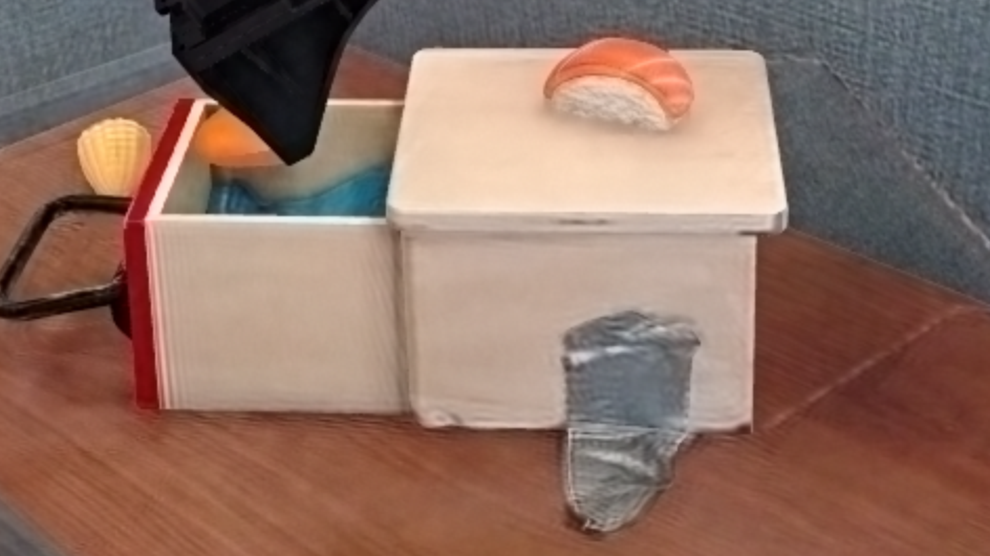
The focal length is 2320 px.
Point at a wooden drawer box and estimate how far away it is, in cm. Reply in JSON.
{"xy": [575, 221], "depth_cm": 85.8}
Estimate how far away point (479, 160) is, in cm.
89.5
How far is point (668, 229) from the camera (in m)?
0.858
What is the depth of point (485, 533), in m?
0.846
